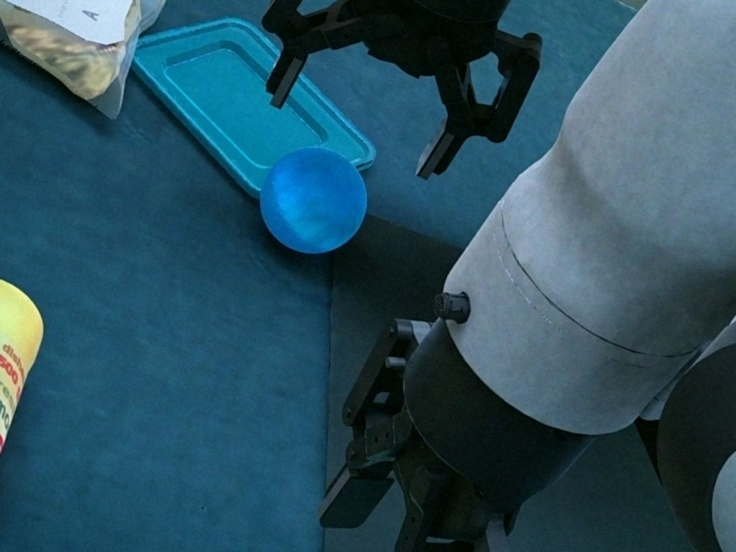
- Tell me the distance from the camera to the point at (236, 517). Roughly is fine.
- About 0.76 metres
- How far does the blue ball seen at (316, 219) lie from the point of view of this shot? Roughly is fine.
- About 0.88 metres
- Which one is closer to the lens, the point at (407, 507) or the point at (333, 210), in this image?
- The point at (407, 507)
- Which one is more in the foreground, the point at (366, 50) or the point at (572, 167)?
- The point at (572, 167)
